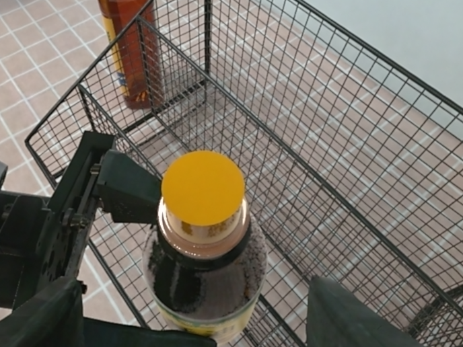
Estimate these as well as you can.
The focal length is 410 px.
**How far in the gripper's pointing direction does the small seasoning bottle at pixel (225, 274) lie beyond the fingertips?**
3.2 centimeters along the approach axis.

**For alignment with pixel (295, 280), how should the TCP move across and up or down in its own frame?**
You'd move 9.9 centimeters right and 16.4 centimeters down.

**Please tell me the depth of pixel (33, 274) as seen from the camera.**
The depth is 18.1 centimeters.

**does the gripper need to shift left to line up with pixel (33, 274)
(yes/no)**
Yes

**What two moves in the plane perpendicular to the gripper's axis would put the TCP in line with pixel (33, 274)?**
It's 7.3 centimeters left and 2.8 centimeters down.

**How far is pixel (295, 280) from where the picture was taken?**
Pixel (295, 280) sits about 43.0 centimeters away.

